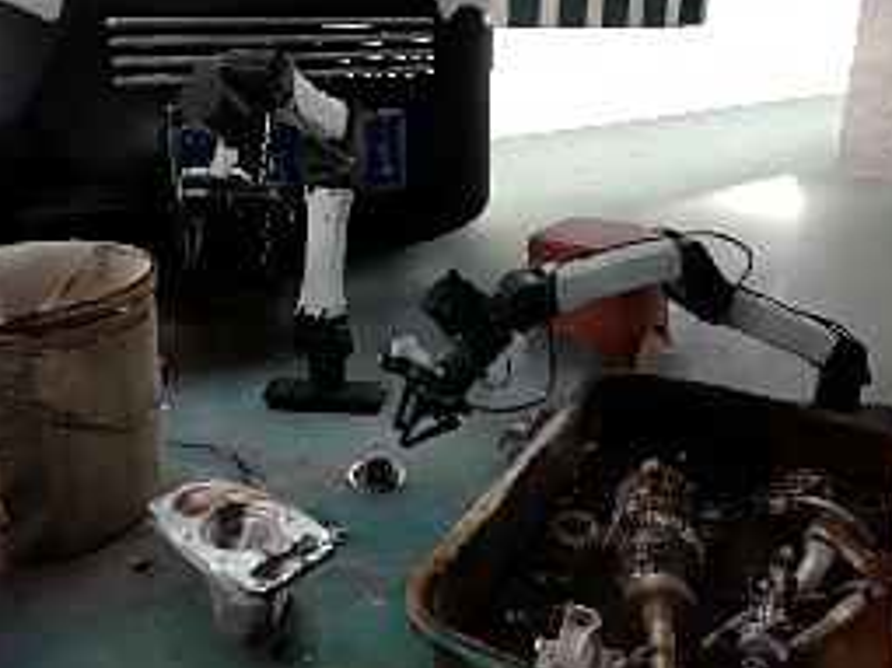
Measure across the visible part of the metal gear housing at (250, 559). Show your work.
Actual size ~ 17.6 cm
Endpoints: (177, 486), (293, 602)
Size in the image = sqrt((293 - 177)**2 + (602 - 486)**2) = 164 px
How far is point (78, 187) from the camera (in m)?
1.313
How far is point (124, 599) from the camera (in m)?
0.875
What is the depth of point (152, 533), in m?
0.987
